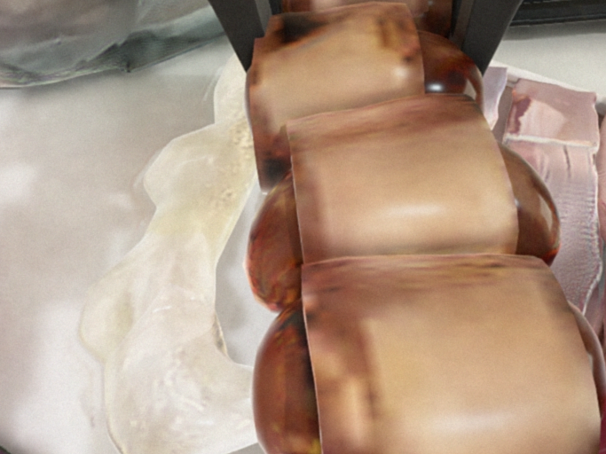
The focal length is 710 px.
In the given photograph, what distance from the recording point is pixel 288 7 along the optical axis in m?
0.14

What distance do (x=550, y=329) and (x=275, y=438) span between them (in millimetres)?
35

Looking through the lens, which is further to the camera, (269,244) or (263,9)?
(263,9)

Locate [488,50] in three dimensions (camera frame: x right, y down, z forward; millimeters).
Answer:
(33, -31, 122)

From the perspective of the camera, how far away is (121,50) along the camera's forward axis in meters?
0.41

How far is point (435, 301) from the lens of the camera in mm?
80

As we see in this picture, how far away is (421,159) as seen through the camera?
0.316ft

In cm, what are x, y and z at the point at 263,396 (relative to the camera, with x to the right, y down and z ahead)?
(-0.5, 2.1, 8.7)

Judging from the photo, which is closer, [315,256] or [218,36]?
[315,256]

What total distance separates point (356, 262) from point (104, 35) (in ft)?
1.12

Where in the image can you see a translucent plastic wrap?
[153,401]

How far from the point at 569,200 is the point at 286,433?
24.2cm

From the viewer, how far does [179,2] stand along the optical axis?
1.297 feet

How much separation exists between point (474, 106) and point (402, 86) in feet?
0.04

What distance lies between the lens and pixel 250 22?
0.12 m

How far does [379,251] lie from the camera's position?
0.09 metres

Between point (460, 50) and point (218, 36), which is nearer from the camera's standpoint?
point (460, 50)

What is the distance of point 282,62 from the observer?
117 millimetres
